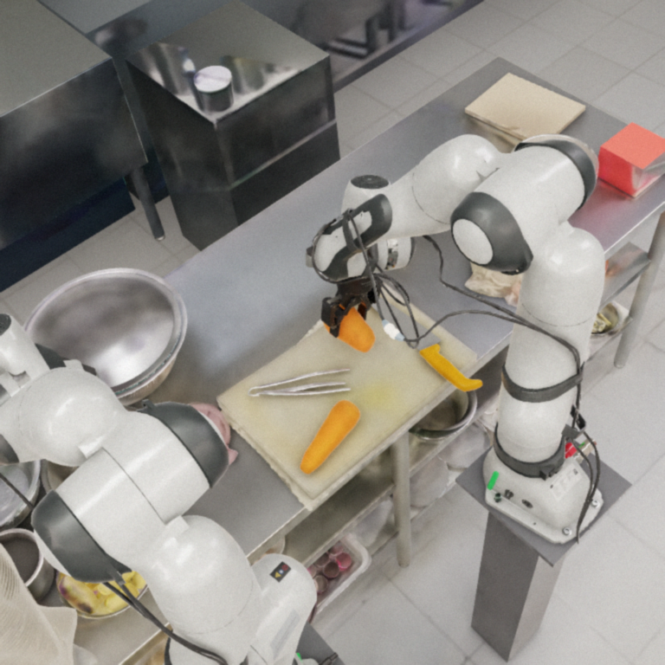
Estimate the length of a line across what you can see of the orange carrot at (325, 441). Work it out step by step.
Physical size ≈ 15.5 cm
Edge pixels: (305, 473), (350, 406)
Size in the image = √((350 - 305)² + (473 - 406)²) = 81 px
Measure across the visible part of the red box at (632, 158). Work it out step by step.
Physical size ≈ 17.1 cm
Edge pixels: (604, 142), (662, 175)
Size in the image = √((662 - 604)² + (175 - 142)²) = 67 px
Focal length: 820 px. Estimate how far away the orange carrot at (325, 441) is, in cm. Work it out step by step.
Distance from the camera = focal length · physical size / size in the image = 820 · 15.5 / 81 = 156.9 cm
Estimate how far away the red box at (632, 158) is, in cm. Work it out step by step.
Distance from the camera = focal length · physical size / size in the image = 820 · 17.1 / 67 = 209.3 cm
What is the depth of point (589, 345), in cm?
246.0
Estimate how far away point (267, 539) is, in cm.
153.0
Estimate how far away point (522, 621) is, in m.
1.941
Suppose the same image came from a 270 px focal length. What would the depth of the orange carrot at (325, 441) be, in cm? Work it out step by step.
Distance from the camera = focal length · physical size / size in the image = 270 · 15.5 / 81 = 51.7 cm
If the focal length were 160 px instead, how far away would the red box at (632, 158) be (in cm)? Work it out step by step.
Distance from the camera = focal length · physical size / size in the image = 160 · 17.1 / 67 = 40.8 cm
